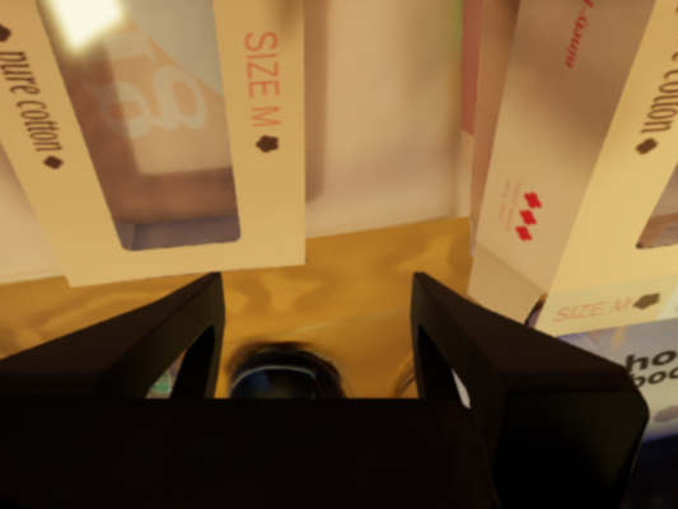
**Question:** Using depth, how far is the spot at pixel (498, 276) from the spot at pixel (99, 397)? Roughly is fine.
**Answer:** About 18 cm

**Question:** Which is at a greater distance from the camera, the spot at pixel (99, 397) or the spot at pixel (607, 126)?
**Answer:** The spot at pixel (607, 126)

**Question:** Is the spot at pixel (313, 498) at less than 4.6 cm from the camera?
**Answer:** No

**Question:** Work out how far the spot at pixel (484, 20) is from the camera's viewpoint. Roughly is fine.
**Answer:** About 20 cm

